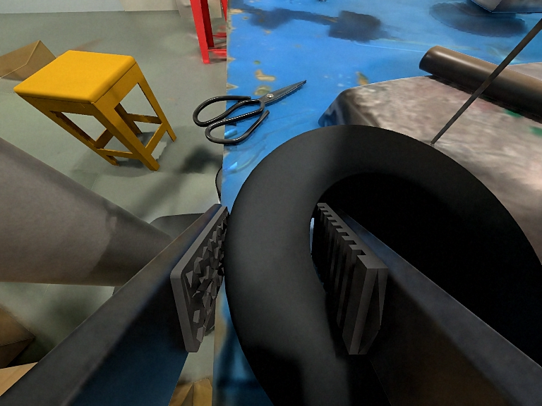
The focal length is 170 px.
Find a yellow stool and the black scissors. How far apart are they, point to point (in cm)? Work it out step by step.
Yellow stool: at (92, 86), depth ≈ 67.3 cm
Black scissors: at (266, 101), depth ≈ 25.8 cm
Difference in the image plane ≈ 75.2 cm
Depth difference = 67.3 − 25.8 = 41.5 cm
Total distance = √(difference in the image plane² + depth difference²) = √(75.2² + 41.5²) = 85.9 cm
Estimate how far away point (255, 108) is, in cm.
26.1
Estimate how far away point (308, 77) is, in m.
0.305
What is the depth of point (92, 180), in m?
1.030
